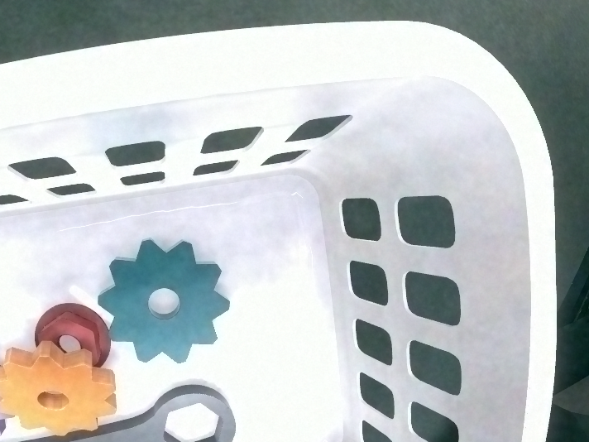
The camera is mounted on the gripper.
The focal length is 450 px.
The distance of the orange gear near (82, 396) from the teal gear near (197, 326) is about 5.5 centimetres.
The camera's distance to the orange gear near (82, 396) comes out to 15.4 centimetres.
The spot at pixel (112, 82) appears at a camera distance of 6.9 centimetres.
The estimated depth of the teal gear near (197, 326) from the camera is 17.6 centimetres.
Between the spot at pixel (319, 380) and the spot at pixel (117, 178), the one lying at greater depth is the spot at pixel (319, 380).
